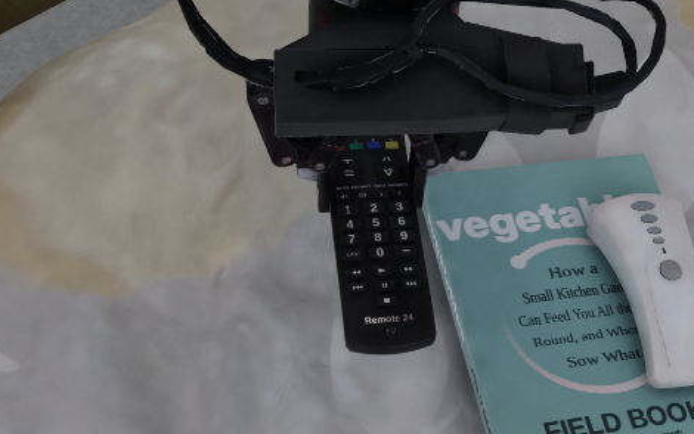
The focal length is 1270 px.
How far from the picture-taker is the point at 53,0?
1.98 metres

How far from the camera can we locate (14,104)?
3.072 ft

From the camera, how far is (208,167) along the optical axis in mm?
879

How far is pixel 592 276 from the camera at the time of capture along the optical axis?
31.54 inches

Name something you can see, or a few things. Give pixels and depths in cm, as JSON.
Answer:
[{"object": "black tv remote", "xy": [393, 253], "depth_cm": 70.7}, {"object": "white remote", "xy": [641, 257], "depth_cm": 77.3}]

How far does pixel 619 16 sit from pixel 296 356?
404 millimetres

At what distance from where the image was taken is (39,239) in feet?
2.75

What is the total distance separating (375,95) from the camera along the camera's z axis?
55.5cm

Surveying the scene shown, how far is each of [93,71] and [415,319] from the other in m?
0.36

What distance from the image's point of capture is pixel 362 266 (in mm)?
701

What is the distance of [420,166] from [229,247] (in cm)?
17.1

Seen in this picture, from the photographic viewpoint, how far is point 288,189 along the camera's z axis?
862mm

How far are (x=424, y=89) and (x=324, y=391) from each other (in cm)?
26.1

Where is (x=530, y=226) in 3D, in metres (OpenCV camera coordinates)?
(0.120, 0.006, 0.823)

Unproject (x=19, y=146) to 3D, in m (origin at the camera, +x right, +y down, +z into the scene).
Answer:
(-0.221, -0.047, 0.881)
